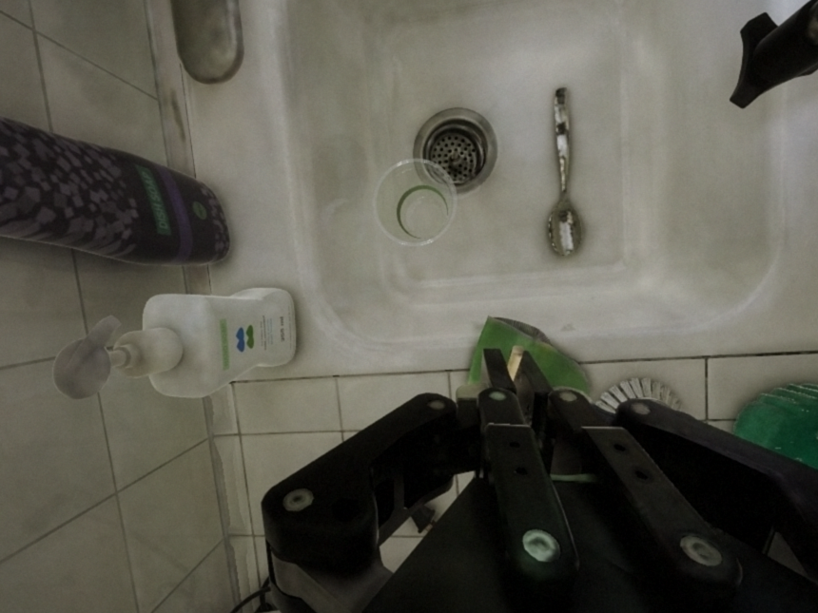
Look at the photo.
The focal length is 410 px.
the clear cup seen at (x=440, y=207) fingertip range (centimetres) = 43.7
left/right shift for the white soap bottle seen at (x=223, y=327) (centimetres) = 17.4 to the left
end effector approach offset of the metal spoon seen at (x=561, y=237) (centimetres) = 40.0
the metal spoon in-plane fingertip correction (centimetres) = 14.3 to the right, 0.5 up
gripper-frame in-plane gripper move to the purple soap bottle seen at (x=26, y=172) (centimetres) = 24.6 to the left, 7.8 up
forward gap from fingertips along the gripper's axis to the purple soap bottle seen at (x=26, y=172) (centimetres) = 7.7
